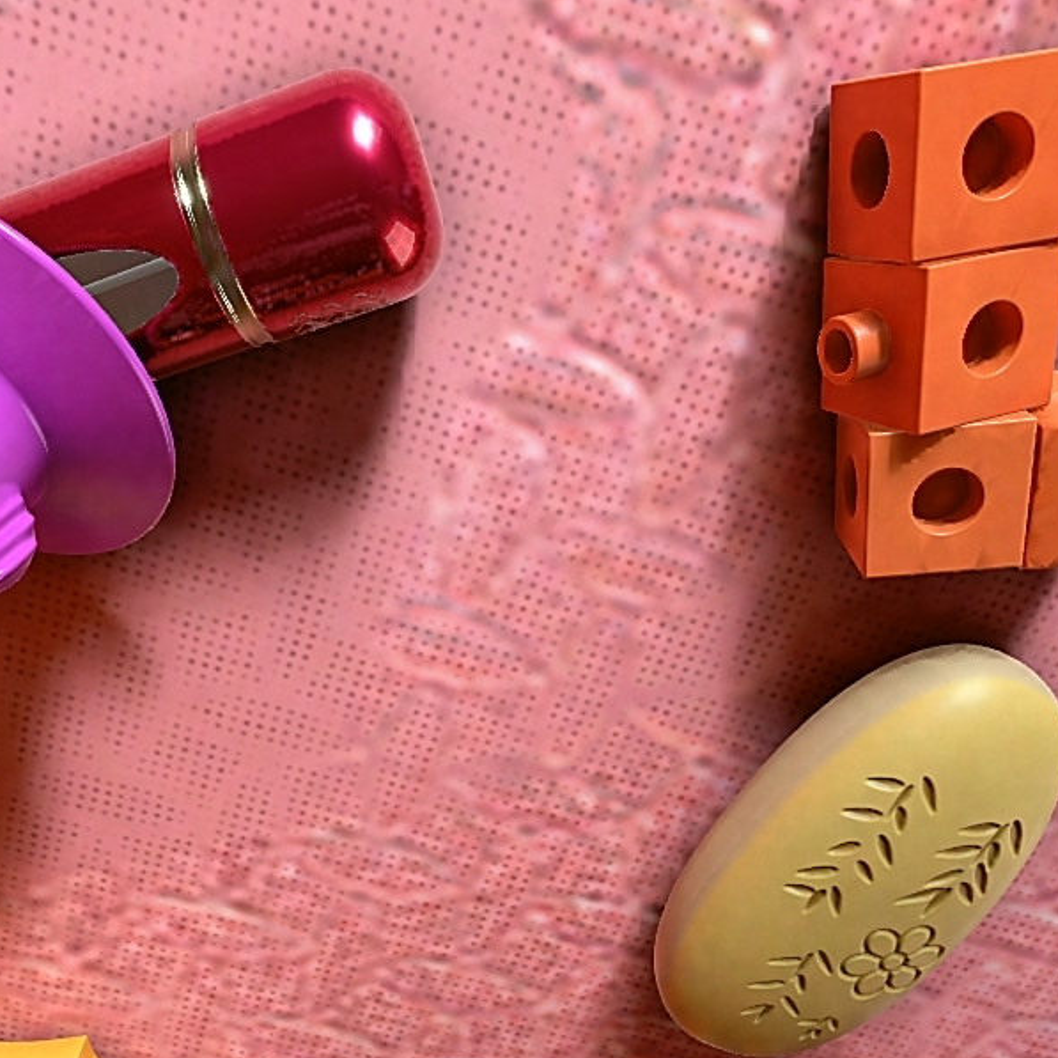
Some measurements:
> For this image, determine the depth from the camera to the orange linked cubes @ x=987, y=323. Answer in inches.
Roughly 5.2in.
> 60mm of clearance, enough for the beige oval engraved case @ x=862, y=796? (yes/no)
Yes
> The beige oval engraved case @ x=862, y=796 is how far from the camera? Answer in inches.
Approximately 5.9in.
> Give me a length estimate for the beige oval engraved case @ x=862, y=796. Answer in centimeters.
It comes to about 7.7cm.
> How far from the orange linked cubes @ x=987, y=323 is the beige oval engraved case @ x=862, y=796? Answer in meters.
~0.064m
